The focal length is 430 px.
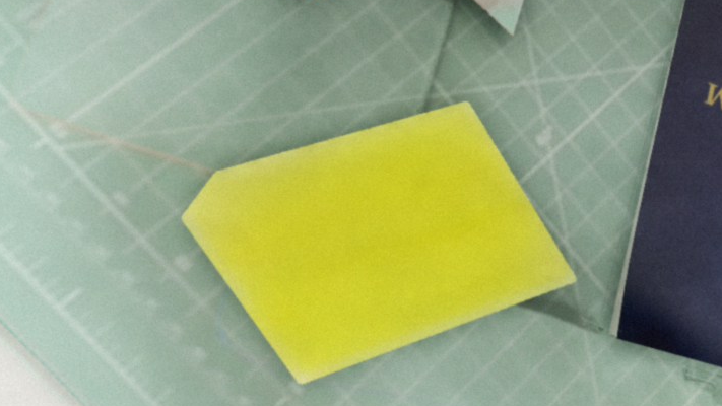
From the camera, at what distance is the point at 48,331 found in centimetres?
12.5

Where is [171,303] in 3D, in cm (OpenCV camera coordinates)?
(-5.6, 3.0, 13.0)

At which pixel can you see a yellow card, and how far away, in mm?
(446, 225), 139 mm

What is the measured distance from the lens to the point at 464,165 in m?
0.14

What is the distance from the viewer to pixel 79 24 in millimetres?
135

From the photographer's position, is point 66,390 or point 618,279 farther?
point 618,279

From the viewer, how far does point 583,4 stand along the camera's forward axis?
0.16m

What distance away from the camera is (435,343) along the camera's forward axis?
0.452 ft

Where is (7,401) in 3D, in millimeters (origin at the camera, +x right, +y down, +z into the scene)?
(-100, 57, 125)

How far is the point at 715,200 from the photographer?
6.02 inches

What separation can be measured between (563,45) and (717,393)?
0.461ft

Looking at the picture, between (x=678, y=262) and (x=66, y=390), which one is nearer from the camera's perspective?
(x=66, y=390)

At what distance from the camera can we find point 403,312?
0.14 m

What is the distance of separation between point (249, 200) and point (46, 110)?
62 millimetres

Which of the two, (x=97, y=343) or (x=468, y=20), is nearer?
(x=97, y=343)

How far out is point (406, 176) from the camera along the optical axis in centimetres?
13.9

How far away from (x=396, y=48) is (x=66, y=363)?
13.8 centimetres

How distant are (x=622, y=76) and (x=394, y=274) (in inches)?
4.39
